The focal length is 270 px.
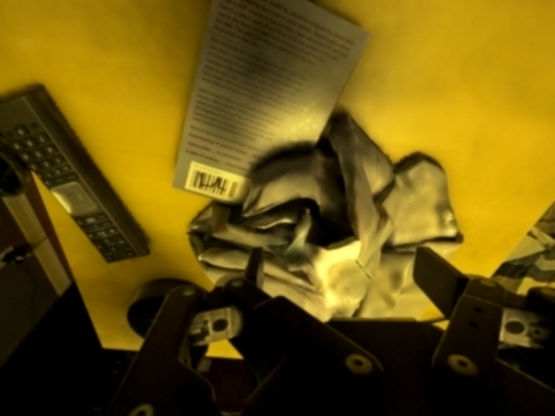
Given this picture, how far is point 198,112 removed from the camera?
0.21m

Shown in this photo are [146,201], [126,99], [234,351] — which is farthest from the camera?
[234,351]

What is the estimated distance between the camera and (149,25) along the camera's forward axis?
20.3 cm

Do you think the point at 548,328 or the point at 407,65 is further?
the point at 407,65

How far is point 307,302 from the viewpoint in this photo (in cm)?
23.5

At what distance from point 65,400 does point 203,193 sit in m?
1.80

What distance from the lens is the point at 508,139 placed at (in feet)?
0.82

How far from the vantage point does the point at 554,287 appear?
926mm

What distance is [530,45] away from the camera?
208 mm

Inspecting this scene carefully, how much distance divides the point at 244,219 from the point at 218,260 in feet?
0.16

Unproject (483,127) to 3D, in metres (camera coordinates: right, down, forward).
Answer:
(0.188, -0.074, 0.244)

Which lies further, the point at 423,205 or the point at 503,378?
the point at 423,205

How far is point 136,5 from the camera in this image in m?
0.20

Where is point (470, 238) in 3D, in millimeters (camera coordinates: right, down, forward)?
(228, 36, 317)

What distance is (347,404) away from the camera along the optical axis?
0.06m

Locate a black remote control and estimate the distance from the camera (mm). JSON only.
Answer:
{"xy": [88, 190], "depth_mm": 255}

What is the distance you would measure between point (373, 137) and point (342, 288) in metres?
0.14

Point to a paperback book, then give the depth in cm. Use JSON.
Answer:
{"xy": [268, 87], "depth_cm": 20.0}

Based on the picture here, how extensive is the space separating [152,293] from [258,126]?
0.838 ft
